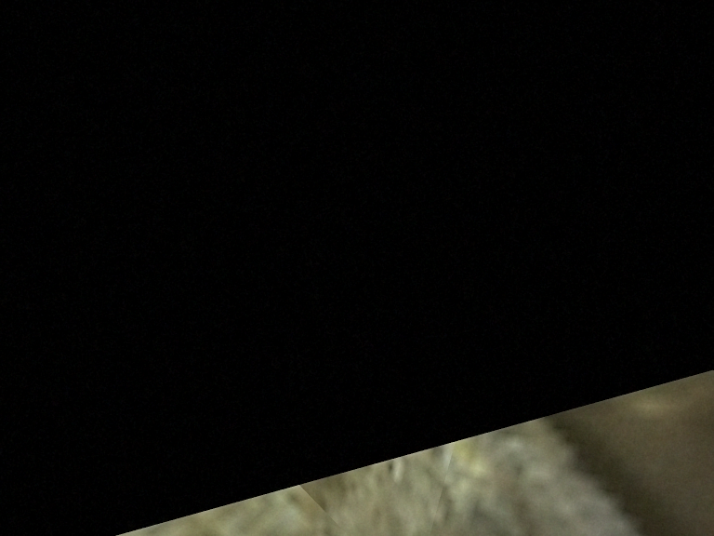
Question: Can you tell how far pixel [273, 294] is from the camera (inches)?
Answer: The z-distance from the camera to pixel [273, 294] is 23.2 inches.

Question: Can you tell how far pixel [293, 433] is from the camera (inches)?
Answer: The z-distance from the camera to pixel [293, 433] is 39.4 inches.

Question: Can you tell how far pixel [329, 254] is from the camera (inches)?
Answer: The z-distance from the camera to pixel [329, 254] is 21.8 inches.

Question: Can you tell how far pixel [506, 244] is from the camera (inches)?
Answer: The z-distance from the camera to pixel [506, 244] is 25.0 inches.

